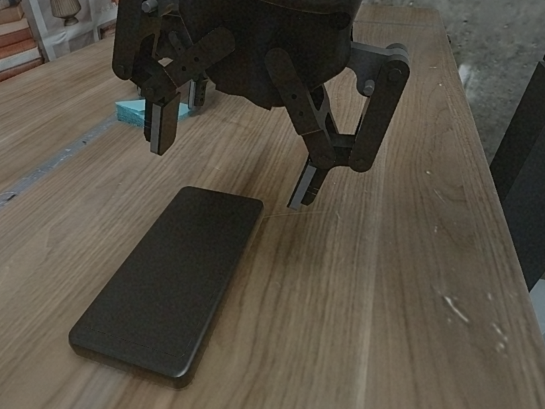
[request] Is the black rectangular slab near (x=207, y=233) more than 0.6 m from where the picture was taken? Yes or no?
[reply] No
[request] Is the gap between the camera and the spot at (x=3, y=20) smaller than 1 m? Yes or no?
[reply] Yes
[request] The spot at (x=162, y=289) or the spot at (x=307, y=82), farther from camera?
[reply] The spot at (x=162, y=289)
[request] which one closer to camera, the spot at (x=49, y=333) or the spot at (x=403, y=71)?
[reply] The spot at (x=403, y=71)
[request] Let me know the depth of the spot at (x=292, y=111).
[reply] About 0.172 m
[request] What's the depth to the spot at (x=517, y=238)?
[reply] About 0.793 m
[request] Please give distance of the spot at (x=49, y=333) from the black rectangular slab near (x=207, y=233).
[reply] About 0.127 m
